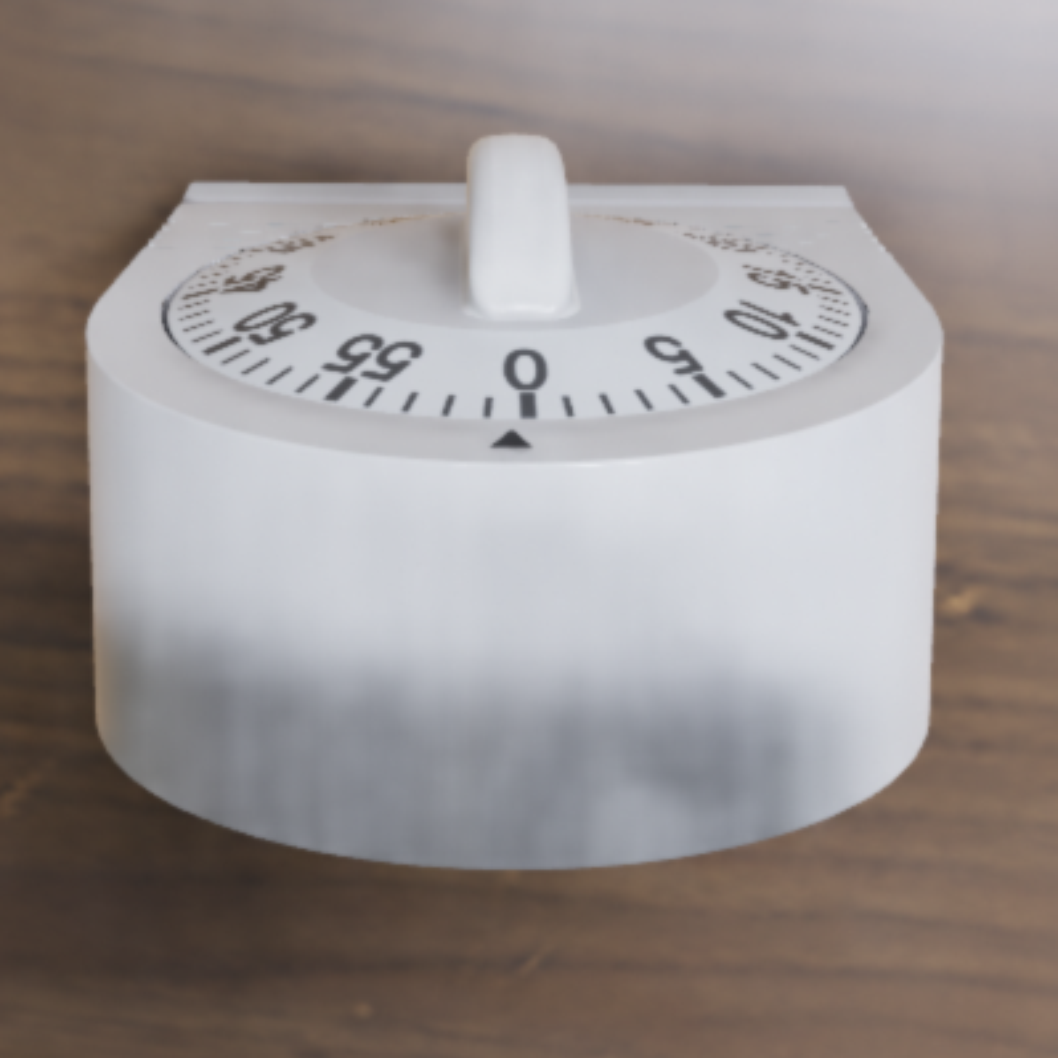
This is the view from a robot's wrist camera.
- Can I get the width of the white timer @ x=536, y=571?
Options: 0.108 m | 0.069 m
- 0.069 m
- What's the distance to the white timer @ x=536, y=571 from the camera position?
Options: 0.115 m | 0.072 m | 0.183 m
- 0.115 m
